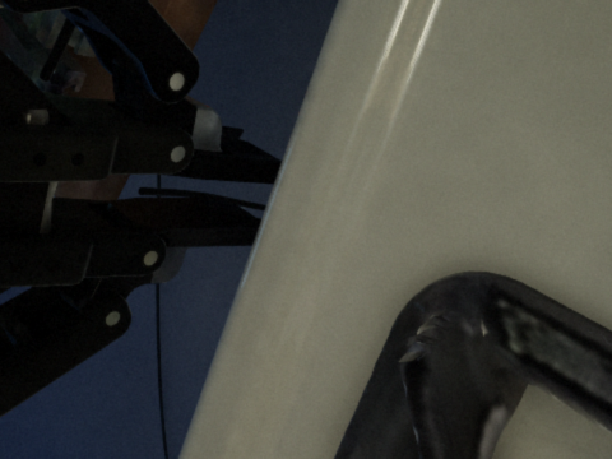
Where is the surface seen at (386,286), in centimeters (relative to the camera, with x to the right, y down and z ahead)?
(1.9, 1.3, 18.5)

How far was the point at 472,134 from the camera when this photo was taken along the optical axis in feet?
0.560

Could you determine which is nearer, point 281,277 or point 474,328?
point 474,328

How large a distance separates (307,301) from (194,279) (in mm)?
1424

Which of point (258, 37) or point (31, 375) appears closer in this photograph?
point (31, 375)

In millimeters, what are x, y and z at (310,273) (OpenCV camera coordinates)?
(1, 11, 194)

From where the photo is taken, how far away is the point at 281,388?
8.01 inches

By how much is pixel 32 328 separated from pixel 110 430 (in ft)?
5.517

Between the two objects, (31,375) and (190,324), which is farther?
(190,324)

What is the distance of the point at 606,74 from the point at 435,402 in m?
0.071

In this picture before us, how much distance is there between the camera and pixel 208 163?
0.208 m

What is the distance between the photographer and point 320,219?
19.0 cm

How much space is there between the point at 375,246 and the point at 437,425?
5.2cm

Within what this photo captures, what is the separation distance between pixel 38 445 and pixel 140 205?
197.1 cm

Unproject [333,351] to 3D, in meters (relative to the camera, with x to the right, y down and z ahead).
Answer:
(0.007, 0.030, 0.195)

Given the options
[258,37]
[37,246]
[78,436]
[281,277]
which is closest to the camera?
[37,246]

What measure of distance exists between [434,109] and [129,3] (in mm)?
71

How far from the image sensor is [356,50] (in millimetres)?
182

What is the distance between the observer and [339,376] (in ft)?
0.636

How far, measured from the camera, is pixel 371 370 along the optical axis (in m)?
0.188

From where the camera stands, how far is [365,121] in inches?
7.20

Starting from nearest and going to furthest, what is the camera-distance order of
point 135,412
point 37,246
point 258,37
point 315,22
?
1. point 37,246
2. point 315,22
3. point 258,37
4. point 135,412

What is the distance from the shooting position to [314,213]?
0.625ft
